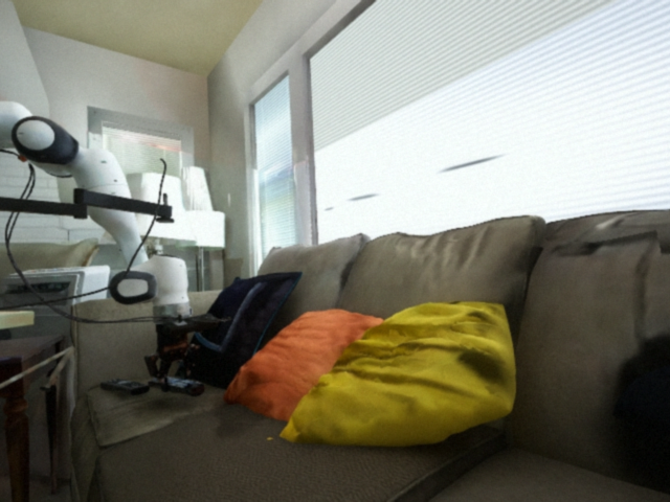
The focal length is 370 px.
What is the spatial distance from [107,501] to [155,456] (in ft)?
0.292

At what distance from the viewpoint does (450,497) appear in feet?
1.626

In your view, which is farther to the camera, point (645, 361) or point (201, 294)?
point (201, 294)

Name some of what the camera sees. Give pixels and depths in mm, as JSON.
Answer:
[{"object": "black remote", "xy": [180, 384], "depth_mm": 952}, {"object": "yellow pillow", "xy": [450, 346], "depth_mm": 605}]

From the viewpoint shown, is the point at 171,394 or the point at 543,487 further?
the point at 171,394

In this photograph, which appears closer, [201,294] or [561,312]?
[561,312]

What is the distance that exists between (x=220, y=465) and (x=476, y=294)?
1.835 ft

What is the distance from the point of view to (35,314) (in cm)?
153.9

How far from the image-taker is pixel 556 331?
60.8 centimetres

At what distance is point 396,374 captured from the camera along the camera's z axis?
60.5 centimetres

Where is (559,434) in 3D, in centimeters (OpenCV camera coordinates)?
(35.5, 29.0, 55.9)

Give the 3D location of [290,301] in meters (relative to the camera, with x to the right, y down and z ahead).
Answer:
(-0.150, 0.176, 1.267)

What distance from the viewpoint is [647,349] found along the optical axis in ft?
1.625

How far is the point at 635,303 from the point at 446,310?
0.289 m

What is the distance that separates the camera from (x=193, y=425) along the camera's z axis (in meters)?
0.789

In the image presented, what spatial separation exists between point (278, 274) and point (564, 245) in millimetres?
856

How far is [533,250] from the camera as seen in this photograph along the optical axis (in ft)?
2.387

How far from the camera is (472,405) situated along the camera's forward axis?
1.744 feet
